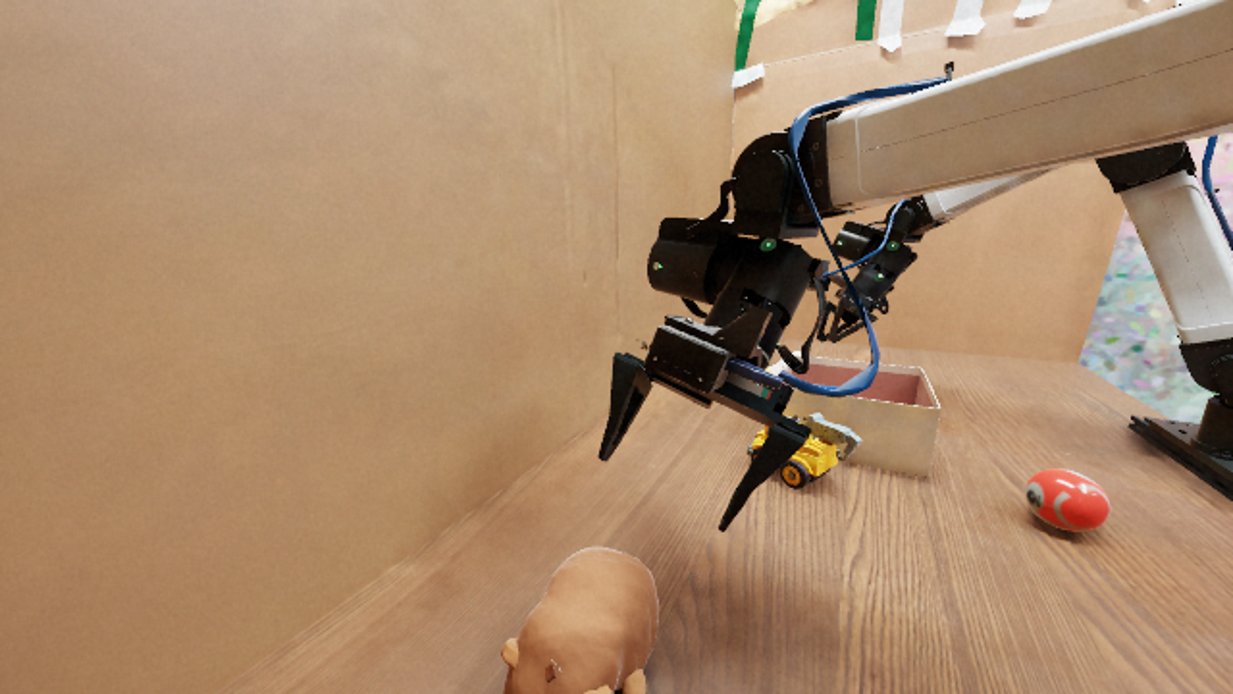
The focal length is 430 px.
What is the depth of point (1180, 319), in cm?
50.6
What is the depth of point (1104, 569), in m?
0.376
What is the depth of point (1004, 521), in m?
0.442
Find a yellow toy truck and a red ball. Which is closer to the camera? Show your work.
Yellow toy truck: pixel (819, 463), depth: about 48.5 cm
Red ball: pixel (1060, 488), depth: about 41.4 cm
Depths: 41.4 < 48.5
Closer to the camera: red ball
